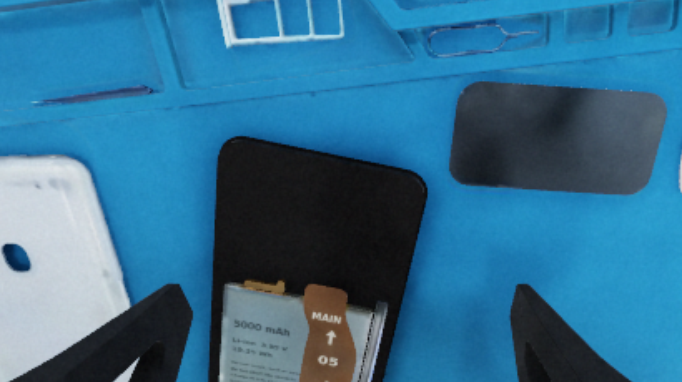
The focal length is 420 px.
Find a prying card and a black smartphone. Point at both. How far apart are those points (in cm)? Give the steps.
Prying card: pixel (569, 125), depth ≈ 13.9 cm
Black smartphone: pixel (318, 318), depth ≈ 16.2 cm
Difference in the image plane ≈ 11.3 cm
Depth difference = 16.2 - 13.9 = 2.3 cm
Straight-line distance = sqrt(difference in the image plane^2 + depth difference^2) = sqrt(11.3^2 + 2.3^2) = 11.5 cm
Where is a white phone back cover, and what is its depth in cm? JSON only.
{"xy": [47, 293], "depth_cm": 16.6}
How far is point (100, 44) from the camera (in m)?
0.135
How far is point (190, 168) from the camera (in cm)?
15.0
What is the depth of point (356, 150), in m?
0.146
